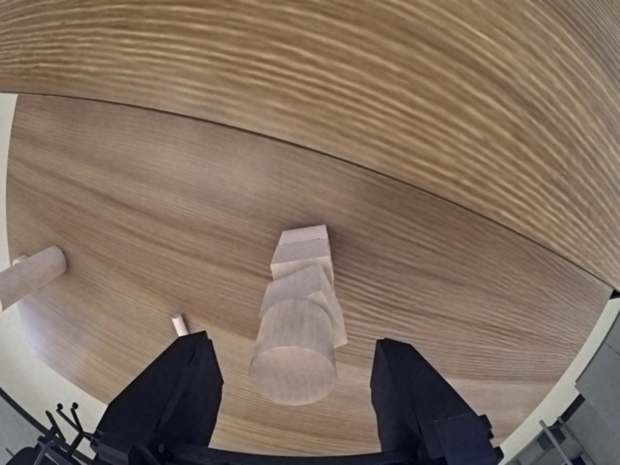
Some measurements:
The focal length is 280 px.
1. Camera distance of the wooden cube at column 281, row 266? Reply in plain English.
The wooden cube at column 281, row 266 sits about 0.134 meters away.
2. Find the depth of the wooden cylinder at column 295, row 356. Reply in plain English.
0.078 meters.
3. the depth at the long cylinder at column 40, row 266? Reply in plain English.
Looks like 0.164 meters.
4. Guess how far the spot at pixel column 387, row 271 is from the lens. Reply in plain English.
The camera is 0.200 meters from the spot at pixel column 387, row 271.
5. which of the spot at pixel column 284, row 32 and the spot at pixel column 461, row 345 does the camera see from farther away
Reply in plain English.
The spot at pixel column 461, row 345 is deeper.
6. Give the depth of the spot at pixel column 425, row 353 relative to the camera. Reply in plain English.
Around 0.223 meters.
7. Which of these is closer to the viewer: the spot at pixel column 229, row 242 or the spot at pixel column 253, row 102? Reply in plain English.
The spot at pixel column 253, row 102 is nearer the lens.
